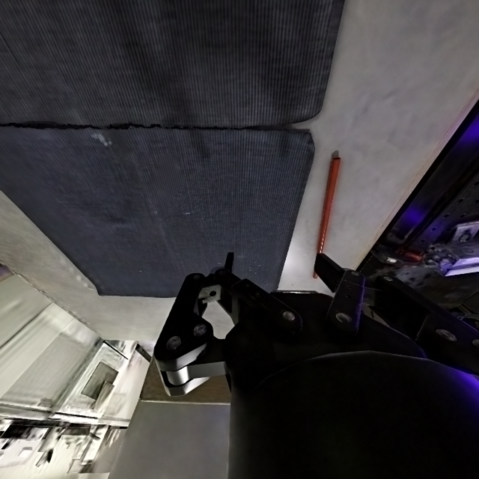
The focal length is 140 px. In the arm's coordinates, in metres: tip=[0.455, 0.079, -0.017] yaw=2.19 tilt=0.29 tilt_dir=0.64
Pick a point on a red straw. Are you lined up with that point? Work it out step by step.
Red straw: at (328, 205)
Where the gripper would land: (264, 221)
Error right in the picture ≈ 0.089 m
Error up in the picture ≈ 0.030 m
Picture right, in the arm's axes = (cos(yaw), sin(yaw)) = (cos(2.19), sin(2.19)) = (-0.580, 0.814)
Picture up, in the arm's axes = (-sin(yaw), cos(yaw)) = (-0.814, -0.580)
Move = error right · picture right + error up · picture up = 0.089 · (-0.580, 0.814) + 0.030 · (-0.814, -0.580) = (-0.076, 0.055) m
New position = tip + move = (0.455, 0.079) + (-0.076, 0.055) = (0.379, 0.134) m
Distance to move = √((-0.076)² + 0.055²) = 0.094 m
Lined up (within 0.02 m)? 0.094 ≥ 0.02, so no
